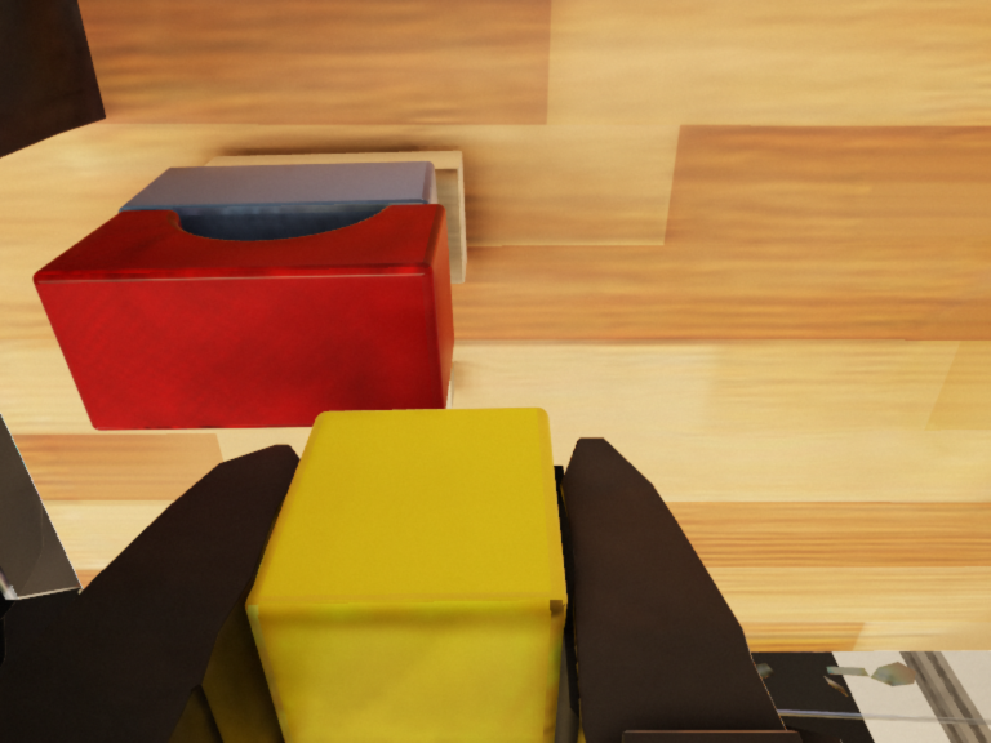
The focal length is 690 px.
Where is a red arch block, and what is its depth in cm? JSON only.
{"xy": [257, 360], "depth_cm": 11.1}
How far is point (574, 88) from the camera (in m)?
0.160
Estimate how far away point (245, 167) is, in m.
0.150
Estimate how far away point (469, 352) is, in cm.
19.7
